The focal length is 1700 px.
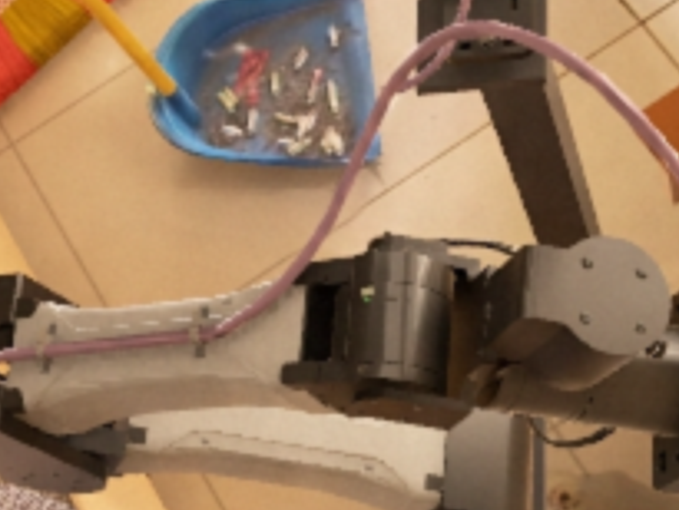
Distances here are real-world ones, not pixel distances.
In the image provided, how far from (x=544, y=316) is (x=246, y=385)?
168mm

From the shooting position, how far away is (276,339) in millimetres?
831

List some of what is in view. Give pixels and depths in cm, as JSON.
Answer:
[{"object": "blue dustpan", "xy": [276, 64], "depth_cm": 218.7}, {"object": "broom", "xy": [14, 48], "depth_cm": 226.0}]

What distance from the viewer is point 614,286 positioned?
0.763 metres

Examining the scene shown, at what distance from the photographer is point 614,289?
30.01 inches

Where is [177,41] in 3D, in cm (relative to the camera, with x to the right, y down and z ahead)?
(-20.4, -26.8, 215.7)

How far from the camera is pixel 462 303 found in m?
0.837

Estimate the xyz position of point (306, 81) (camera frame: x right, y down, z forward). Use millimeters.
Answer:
(-41, -219, 2166)

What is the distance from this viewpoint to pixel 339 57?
7.109ft

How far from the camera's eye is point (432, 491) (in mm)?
1017

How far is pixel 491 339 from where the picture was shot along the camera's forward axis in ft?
2.560

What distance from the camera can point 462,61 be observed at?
4.294 ft
